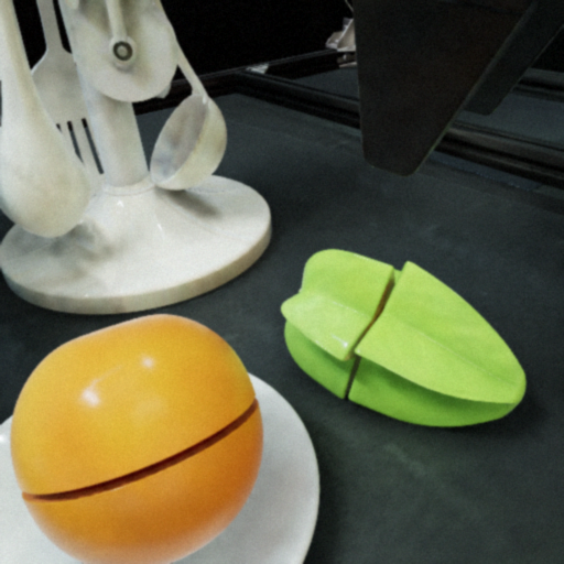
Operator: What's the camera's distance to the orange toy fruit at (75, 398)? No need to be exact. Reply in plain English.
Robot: The distance between the lens and the orange toy fruit at (75, 398) is 10 centimetres.
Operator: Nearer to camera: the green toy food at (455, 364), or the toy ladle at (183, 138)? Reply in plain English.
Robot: Out of the green toy food at (455, 364) and the toy ladle at (183, 138), closest to the camera is the green toy food.
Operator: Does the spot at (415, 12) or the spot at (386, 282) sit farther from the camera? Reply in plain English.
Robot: Of the spot at (415, 12) and the spot at (386, 282), the camera is farther from the spot at (386, 282).
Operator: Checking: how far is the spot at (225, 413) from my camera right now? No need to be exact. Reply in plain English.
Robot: The z-distance from the camera to the spot at (225, 413) is 11 centimetres.
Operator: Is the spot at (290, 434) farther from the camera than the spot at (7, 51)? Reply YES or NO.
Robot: NO
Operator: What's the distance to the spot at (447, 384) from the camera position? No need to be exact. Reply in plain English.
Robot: The spot at (447, 384) is at a depth of 15 centimetres.
